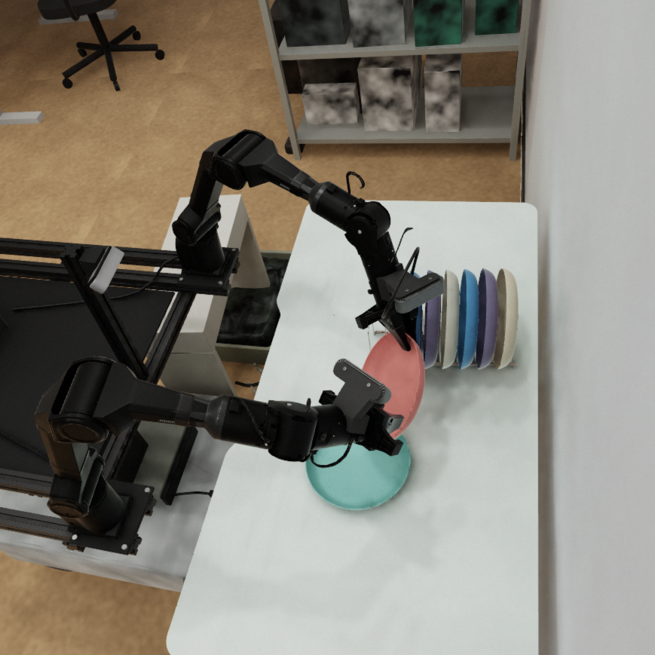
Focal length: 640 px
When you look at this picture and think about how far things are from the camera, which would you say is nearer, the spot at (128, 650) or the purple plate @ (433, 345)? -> The purple plate @ (433, 345) is the nearer one.
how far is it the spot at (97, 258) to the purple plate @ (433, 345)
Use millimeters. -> 621 mm or so.
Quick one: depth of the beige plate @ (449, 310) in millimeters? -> Looks like 1196 mm.
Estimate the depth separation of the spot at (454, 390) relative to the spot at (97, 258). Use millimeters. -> Just about 247 mm.
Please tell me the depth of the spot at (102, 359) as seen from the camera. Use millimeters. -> 796 mm or so.
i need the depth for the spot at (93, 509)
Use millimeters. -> Close to 1013 mm.
